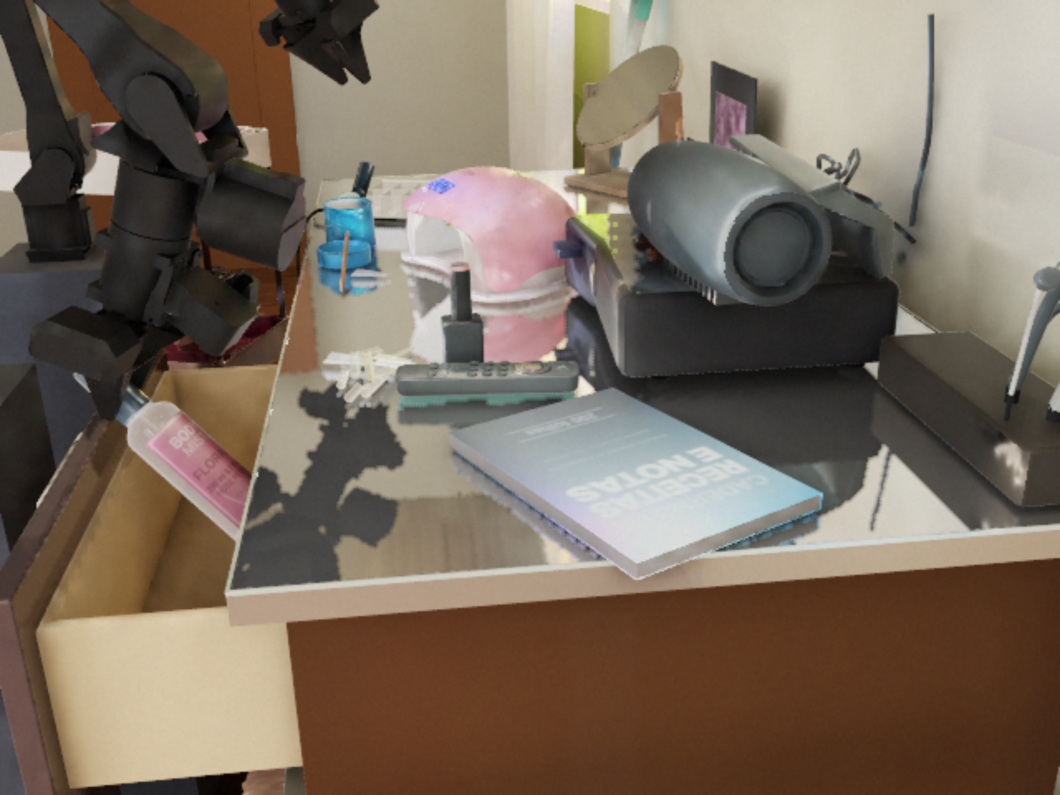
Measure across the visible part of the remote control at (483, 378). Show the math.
Real size ≈ 14.3 cm
Opposite edges: (394, 378), (579, 378)
Apparent size = 579 − 394 = 185 px
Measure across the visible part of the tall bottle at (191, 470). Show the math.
Real size ≈ 4.6 cm
Opposite edges: (176, 488), (217, 442)
Apparent size = √((217 − 176)² + (488 − 442)²) = 62 px
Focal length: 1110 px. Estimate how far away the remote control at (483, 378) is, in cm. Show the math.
Distance from the camera = focal length × real size ÷ apparent size = 1110 × 14.3 ÷ 185 = 85.8 cm
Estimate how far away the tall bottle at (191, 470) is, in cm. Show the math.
Distance from the camera = focal length × real size ÷ apparent size = 1110 × 4.6 ÷ 62 = 82.4 cm
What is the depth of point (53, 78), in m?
1.211
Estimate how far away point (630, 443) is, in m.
0.753
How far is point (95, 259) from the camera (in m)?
1.268
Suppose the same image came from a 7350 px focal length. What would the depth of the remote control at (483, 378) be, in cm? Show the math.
Distance from the camera = focal length × real size ÷ apparent size = 7350 × 14.3 ÷ 185 = 568.1 cm
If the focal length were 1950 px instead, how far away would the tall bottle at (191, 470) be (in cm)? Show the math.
Distance from the camera = focal length × real size ÷ apparent size = 1950 × 4.6 ÷ 62 = 144.7 cm
